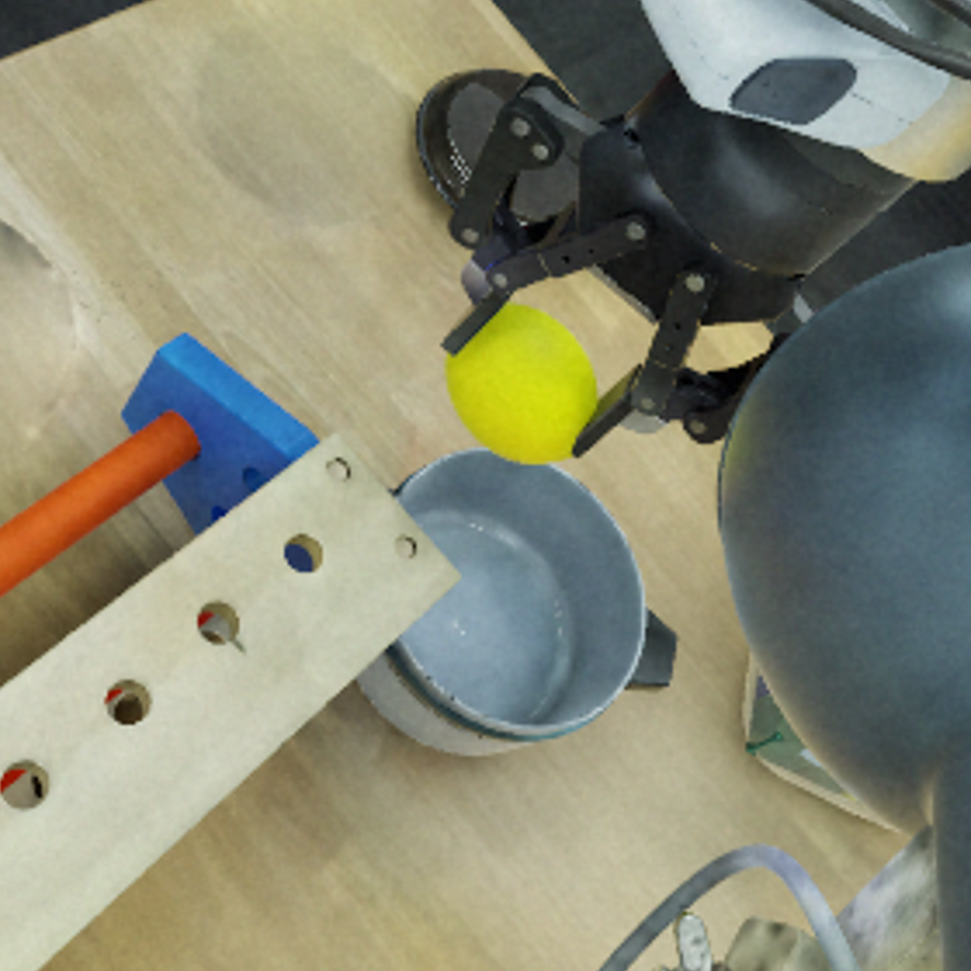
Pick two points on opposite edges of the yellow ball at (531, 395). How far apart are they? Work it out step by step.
Physical size ≈ 5.3 cm
Edges: (476, 333), (573, 443)
Size in pixels = √((573 − 476)² + (443 − 333)²) = 147 px
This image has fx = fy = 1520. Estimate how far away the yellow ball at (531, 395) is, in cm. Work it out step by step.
Distance = focal length × physical size / size in pixels = 1520 × 5.3 / 147 = 54.8 cm
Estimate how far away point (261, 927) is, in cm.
58.0
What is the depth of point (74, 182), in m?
0.69
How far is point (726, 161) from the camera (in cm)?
42.9
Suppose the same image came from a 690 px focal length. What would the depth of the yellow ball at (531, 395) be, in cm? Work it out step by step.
Distance = focal length × physical size / size in pixels = 690 × 5.3 / 147 = 24.9 cm
